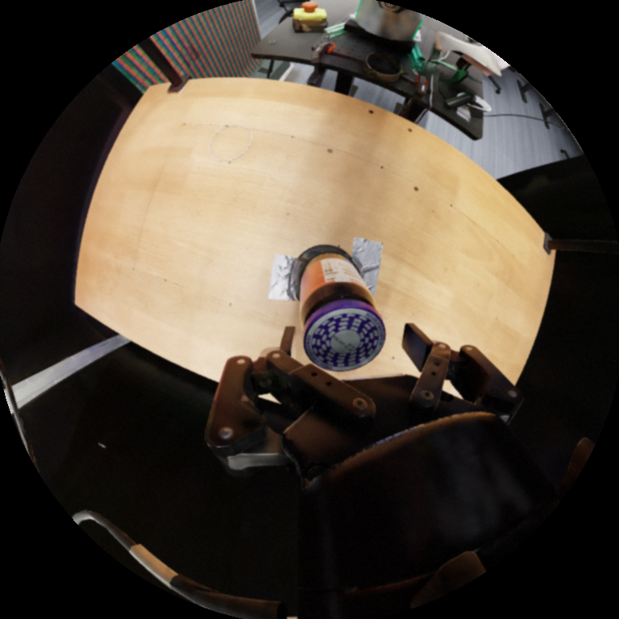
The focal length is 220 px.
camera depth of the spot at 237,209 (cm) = 31
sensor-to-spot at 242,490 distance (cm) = 41
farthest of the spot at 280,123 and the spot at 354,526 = spot at 280,123
